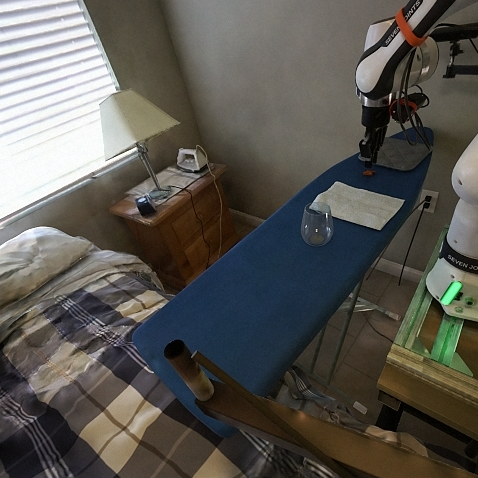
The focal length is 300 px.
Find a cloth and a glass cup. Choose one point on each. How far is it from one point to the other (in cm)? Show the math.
Cloth: at (373, 214), depth ≈ 89.9 cm
Glass cup: at (314, 223), depth ≈ 78.4 cm
Gap across the image ≈ 20.3 cm
Depth gap = 89.9 - 78.4 = 11.5 cm
Distance = √(gap across the image² + depth gap²) = √(20.3² + 11.5²) = 23.3 cm
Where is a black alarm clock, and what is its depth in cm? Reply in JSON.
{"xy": [148, 208], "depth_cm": 155.8}
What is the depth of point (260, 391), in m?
0.592
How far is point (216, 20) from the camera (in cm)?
155.5
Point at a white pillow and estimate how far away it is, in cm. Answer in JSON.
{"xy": [24, 256], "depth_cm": 117.1}
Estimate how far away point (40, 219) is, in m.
1.587
